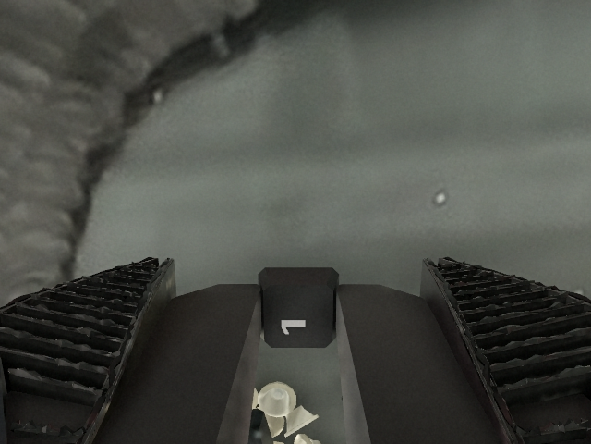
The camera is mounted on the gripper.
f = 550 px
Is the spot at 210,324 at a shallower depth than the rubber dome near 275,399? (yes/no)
Yes.
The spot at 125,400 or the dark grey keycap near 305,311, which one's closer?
The spot at 125,400 is the nearer one.
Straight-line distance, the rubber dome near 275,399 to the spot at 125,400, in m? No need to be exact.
That's roughly 0.10 m.
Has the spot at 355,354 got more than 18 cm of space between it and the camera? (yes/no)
No.
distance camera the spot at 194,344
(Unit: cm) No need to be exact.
The camera is 8 cm from the spot at 194,344.
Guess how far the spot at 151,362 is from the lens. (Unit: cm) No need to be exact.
It's 7 cm away.
